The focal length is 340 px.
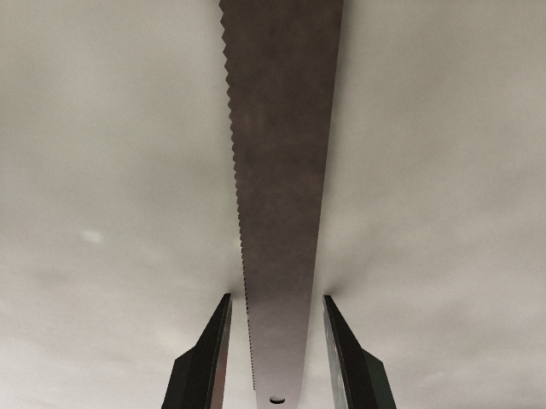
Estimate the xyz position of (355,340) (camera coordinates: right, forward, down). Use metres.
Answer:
(0.026, 0.107, 0.042)

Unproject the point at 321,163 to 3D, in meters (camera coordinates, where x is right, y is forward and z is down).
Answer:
(0.013, 0.092, -0.011)

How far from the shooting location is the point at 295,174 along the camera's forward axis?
95mm

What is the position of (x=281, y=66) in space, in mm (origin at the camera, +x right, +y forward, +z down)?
(2, 76, -31)

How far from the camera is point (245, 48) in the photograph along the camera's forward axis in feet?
0.243

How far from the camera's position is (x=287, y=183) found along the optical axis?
0.097 metres

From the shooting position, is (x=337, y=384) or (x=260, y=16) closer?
(x=260, y=16)

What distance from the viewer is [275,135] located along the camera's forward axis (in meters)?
0.087

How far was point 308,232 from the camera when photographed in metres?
0.108

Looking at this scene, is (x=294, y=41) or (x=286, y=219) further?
(x=286, y=219)

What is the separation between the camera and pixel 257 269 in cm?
12.0

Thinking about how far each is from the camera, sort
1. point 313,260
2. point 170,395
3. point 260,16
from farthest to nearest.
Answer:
point 313,260, point 170,395, point 260,16

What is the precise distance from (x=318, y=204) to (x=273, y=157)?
21 millimetres

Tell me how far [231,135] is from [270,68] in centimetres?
2.0

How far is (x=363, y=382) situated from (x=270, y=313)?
0.050m

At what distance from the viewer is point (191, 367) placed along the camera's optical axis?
97 mm

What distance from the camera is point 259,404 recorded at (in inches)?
7.56

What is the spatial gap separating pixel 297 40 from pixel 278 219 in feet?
0.167

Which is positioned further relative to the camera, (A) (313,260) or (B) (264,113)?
(A) (313,260)

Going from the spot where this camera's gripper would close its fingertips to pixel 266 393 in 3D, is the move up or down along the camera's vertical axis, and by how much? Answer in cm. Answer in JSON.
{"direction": "down", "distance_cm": 6.4}

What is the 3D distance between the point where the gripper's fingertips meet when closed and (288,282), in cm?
1.3

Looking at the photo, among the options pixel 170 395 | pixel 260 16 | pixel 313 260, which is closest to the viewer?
pixel 260 16

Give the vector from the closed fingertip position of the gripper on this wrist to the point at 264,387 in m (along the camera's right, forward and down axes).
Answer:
(-0.006, 0.045, 0.058)

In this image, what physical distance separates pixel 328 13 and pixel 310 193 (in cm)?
4.6

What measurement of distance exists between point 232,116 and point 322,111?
0.022 m

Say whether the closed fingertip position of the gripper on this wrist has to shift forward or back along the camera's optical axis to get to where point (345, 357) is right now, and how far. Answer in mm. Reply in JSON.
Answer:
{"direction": "back", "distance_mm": 33}

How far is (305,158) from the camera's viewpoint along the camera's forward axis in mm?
92
